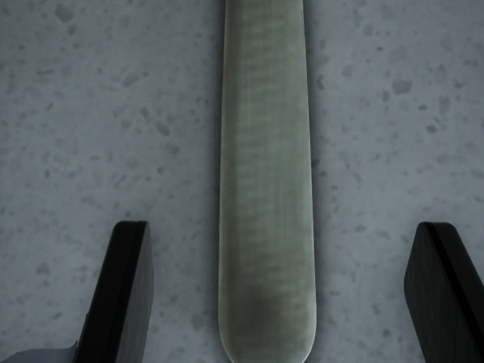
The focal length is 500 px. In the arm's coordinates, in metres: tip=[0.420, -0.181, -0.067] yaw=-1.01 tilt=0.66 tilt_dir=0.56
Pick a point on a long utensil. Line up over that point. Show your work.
Long utensil: at (272, 179)
Where the gripper would land: (273, 230)
Gap right in the image ≈ 0.000 m
Gap up in the image ≈ 0.013 m
Image right, in the arm's axes = (cos(yaw), sin(yaw)) = (cos(-1.01), sin(-1.01)) = (0.532, -0.847)
Image up, in the arm's axes = (-sin(yaw), cos(yaw)) = (0.847, 0.532)
Move = gap right × image right + gap up × image up = 0.000 × (0.532, -0.847) + 0.013 × (0.847, 0.532) = (0.011, 0.007) m
Target = tip + move = (0.420, -0.181) + (0.011, 0.007) = (0.431, -0.174) m
Length of the move = √(0.011² + 0.007²) = 0.013 m
Already lined up (within 0.02 m)? 0.013 < 0.02, so yes
